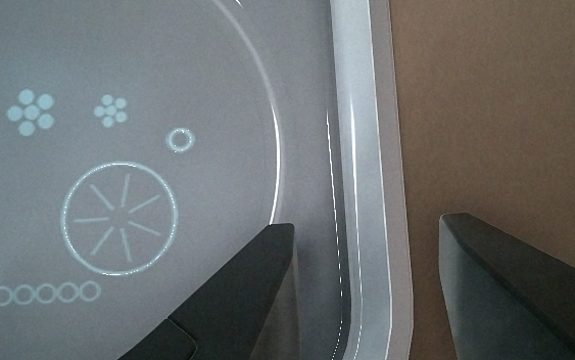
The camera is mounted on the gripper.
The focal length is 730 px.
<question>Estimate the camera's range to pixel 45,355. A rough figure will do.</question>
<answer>I'd estimate 12 cm.</answer>
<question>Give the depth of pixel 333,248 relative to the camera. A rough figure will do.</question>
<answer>Roughly 12 cm.</answer>
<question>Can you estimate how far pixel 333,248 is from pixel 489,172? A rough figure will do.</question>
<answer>That's roughly 3 cm.</answer>
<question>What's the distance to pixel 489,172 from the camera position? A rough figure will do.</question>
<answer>About 13 cm from the camera.</answer>
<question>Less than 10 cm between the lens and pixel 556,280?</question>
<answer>Yes.</answer>
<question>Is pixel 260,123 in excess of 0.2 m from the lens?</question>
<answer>No.</answer>
